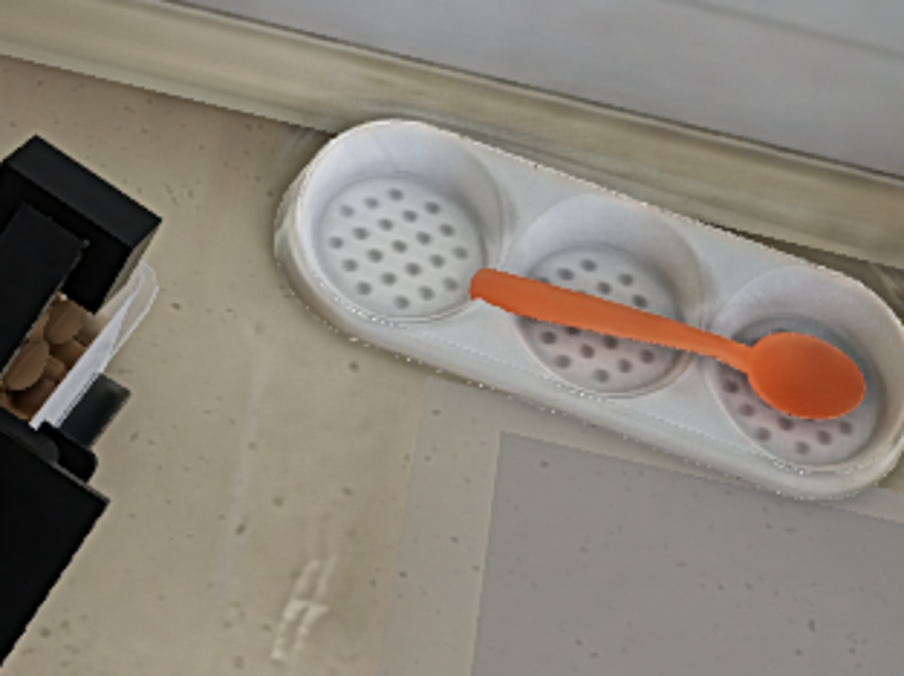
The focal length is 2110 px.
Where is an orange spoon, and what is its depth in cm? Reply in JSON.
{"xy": [833, 377], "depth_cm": 90.2}
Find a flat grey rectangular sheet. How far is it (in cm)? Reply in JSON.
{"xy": [700, 576], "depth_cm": 83.8}
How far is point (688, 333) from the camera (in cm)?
88.7
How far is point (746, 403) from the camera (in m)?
0.897
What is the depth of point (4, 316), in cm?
55.7
